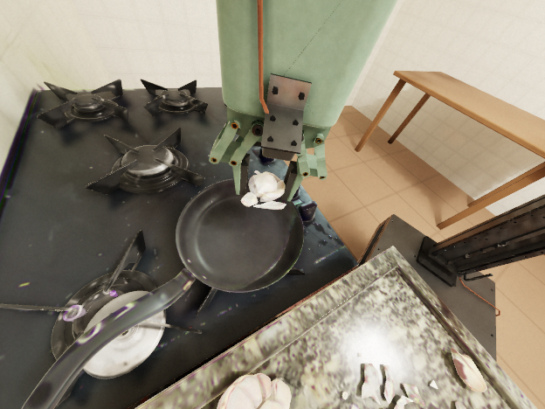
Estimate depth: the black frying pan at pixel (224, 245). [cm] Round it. about 27 cm
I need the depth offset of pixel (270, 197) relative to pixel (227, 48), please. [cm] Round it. about 10 cm
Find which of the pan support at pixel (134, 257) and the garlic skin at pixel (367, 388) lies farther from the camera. the pan support
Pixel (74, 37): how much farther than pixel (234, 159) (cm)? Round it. about 69 cm
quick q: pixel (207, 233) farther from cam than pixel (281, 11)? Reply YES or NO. YES
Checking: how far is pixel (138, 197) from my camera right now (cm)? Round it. about 34 cm
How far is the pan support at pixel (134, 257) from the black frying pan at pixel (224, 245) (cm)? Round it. about 13 cm
